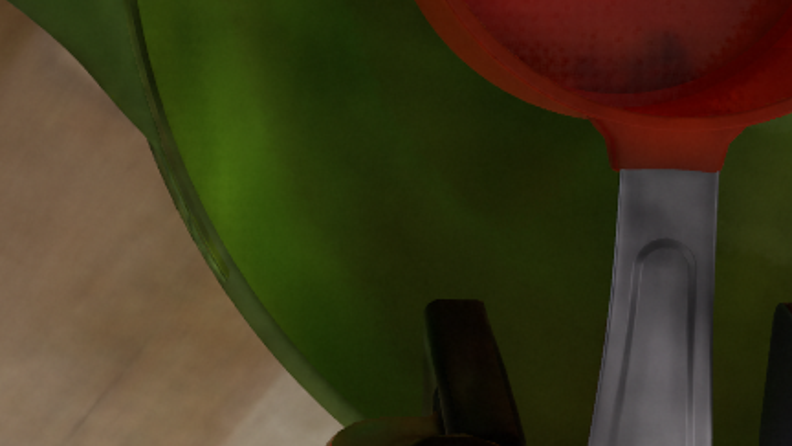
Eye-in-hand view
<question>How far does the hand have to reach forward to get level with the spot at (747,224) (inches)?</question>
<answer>2.6 inches</answer>
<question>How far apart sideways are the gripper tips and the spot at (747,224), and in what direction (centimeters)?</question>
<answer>3.3 centimeters to the right</answer>
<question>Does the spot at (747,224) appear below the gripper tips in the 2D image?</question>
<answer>no</answer>
